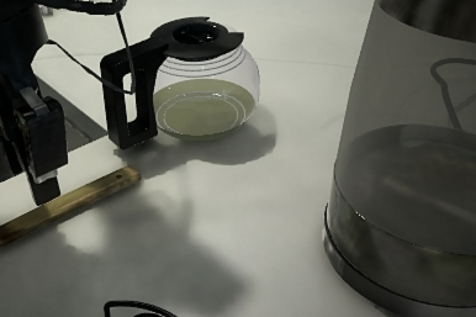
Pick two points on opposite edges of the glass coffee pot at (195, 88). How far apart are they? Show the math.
Actual size ≈ 16.0 cm
Edge pixels: (102, 89), (258, 71)
Size in pixels = √((258 − 102)² + (89 − 71)²) = 157 px
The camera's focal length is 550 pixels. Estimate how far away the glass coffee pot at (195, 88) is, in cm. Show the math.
Distance = focal length × actual size / size in pixels = 550 × 16.0 / 157 = 56.1 cm
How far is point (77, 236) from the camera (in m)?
0.474
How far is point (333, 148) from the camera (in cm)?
55.5
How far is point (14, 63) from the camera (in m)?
0.369
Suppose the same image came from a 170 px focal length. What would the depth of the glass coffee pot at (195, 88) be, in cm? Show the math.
Distance = focal length × actual size / size in pixels = 170 × 16.0 / 157 = 17.3 cm
